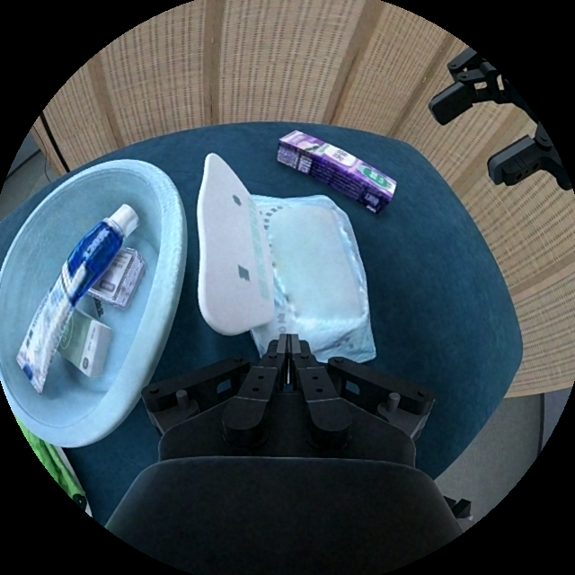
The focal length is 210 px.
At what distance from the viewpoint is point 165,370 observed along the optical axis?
15.8 centimetres

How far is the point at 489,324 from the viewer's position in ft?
0.827

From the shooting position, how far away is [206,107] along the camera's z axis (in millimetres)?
609

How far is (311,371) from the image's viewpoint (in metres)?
0.084

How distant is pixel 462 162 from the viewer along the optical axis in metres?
0.531

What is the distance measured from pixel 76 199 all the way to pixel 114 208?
55 millimetres

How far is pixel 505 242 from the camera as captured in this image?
485 mm

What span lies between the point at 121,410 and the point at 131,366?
0.026m

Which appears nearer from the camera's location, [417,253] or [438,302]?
[438,302]

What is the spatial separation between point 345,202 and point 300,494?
311mm

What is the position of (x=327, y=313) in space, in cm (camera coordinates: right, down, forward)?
(3.2, 2.0, 16.3)

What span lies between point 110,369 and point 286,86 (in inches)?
35.68

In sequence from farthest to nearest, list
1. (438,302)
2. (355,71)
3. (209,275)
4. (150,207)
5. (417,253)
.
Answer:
1. (355,71)
2. (417,253)
3. (438,302)
4. (150,207)
5. (209,275)

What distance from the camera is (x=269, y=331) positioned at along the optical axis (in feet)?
0.498

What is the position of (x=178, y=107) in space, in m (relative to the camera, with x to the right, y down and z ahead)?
(-0.471, -0.777, 0.568)

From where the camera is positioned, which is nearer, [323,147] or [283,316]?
[283,316]

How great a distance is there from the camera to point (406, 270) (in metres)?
0.250

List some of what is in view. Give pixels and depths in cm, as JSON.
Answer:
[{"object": "purple toothpaste box", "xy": [330, 172], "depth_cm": 26.3}]
